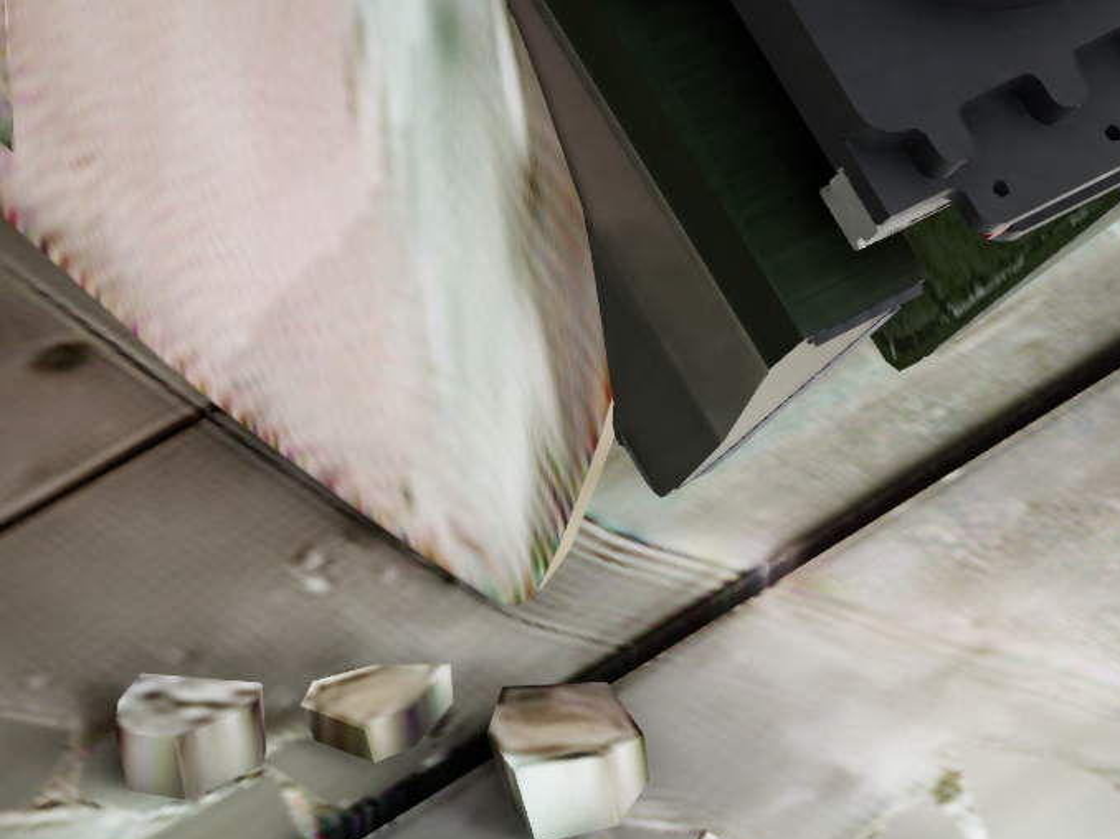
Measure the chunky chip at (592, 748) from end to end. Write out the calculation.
Actual span ≈ 2.3 cm
Opposite edges: (499, 770), (644, 737)
Span in the image = √((644 - 499)² + (770 - 737)²) = 149 px
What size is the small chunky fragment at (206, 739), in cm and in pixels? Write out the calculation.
Actual span ≈ 2.4 cm
Opposite edges: (114, 732), (265, 744)
Span in the image = √((265 - 114)² + (744 - 732)²) = 151 px
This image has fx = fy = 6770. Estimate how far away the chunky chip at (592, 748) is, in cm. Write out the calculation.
Distance from the camera = focal length × actual span / span in the image = 6770 × 2.3 / 149 = 104.5 cm
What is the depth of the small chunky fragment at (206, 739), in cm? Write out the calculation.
Distance from the camera = focal length × actual span / span in the image = 6770 × 2.4 / 151 = 107.6 cm
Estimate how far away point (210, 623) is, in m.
1.055
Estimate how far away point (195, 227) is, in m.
1.085
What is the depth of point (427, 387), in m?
1.055
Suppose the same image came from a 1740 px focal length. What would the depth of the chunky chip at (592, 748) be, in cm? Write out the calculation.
Distance from the camera = focal length × actual span / span in the image = 1740 × 2.3 / 149 = 26.9 cm
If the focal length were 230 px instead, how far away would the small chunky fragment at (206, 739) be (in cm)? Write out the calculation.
Distance from the camera = focal length × actual span / span in the image = 230 × 2.4 / 151 = 3.7 cm
